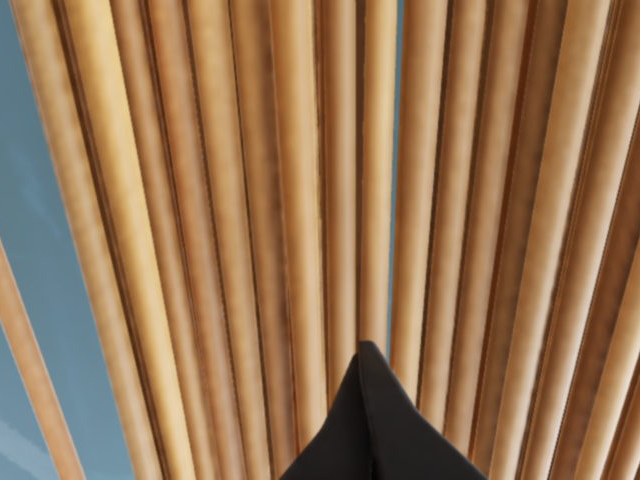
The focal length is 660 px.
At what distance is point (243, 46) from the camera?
0.125m

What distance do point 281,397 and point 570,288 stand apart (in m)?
0.077

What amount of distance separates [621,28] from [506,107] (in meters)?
0.025

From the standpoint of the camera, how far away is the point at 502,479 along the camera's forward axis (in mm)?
179

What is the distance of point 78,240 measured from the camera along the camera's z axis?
13.9 centimetres

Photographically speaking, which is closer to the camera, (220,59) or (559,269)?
(220,59)

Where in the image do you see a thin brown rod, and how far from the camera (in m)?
(456,153), 0.136 m

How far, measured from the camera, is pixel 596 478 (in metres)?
0.179

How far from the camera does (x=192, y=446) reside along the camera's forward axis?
0.601 feet

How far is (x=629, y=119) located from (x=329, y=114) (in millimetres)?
57

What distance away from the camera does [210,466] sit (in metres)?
0.189

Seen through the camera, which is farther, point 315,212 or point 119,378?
point 119,378

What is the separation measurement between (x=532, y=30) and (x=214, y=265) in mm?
85

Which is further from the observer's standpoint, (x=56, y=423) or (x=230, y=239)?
(x=56, y=423)

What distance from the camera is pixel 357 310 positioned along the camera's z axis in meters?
0.167

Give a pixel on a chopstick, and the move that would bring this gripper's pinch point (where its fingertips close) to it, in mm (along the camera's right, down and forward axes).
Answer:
(40, 386), offset (-89, 15, 57)

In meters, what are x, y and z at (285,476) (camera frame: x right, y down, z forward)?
(-0.005, 0.031, 0.088)

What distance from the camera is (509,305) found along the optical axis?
0.156 m

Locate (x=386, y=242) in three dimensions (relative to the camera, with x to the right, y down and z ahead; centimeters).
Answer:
(1.5, 0.1, 14.8)
